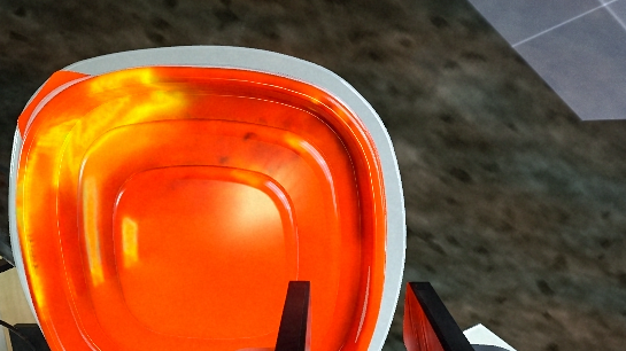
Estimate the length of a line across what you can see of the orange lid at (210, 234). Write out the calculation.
Actual size ≈ 15.2 cm
Endpoints: (17, 227), (386, 242)
Size in the image = sqrt((386 - 17)^2 + (242 - 227)^2) = 369 px
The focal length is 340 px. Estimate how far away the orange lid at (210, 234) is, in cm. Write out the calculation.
Depth = focal length * actual size / size in the image = 340 * 15.2 / 369 = 14.0 cm
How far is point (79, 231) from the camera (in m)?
0.15
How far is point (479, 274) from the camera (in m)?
0.24
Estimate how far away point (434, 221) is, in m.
0.23
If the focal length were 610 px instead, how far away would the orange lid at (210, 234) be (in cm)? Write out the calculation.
Depth = focal length * actual size / size in the image = 610 * 15.2 / 369 = 25.1 cm
